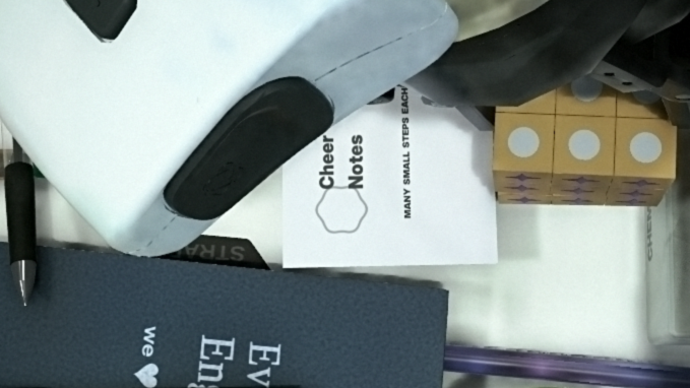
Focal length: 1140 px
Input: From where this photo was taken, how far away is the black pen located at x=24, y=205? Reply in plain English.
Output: The range from the camera to the black pen located at x=24, y=205 is 16.4 inches.
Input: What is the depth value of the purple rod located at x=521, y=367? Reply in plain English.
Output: The photo places the purple rod located at x=521, y=367 at a depth of 16.4 inches.
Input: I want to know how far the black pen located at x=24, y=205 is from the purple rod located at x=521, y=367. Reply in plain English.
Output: distance from the black pen located at x=24, y=205 to the purple rod located at x=521, y=367 is roughly 7.5 inches
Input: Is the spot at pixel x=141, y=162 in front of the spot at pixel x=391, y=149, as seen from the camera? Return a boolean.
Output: true
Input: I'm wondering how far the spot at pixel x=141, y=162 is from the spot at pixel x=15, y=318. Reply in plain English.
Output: A straight line from the spot at pixel x=15, y=318 to the spot at pixel x=141, y=162 would be 10.2 inches long.
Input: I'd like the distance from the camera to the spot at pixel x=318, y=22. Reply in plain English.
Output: The spot at pixel x=318, y=22 lies at roughly 6.3 inches from the camera.
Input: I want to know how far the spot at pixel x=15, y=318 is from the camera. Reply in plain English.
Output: The spot at pixel x=15, y=318 lies at roughly 16.3 inches from the camera.
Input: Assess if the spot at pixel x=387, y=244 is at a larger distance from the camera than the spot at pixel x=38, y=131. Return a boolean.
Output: true
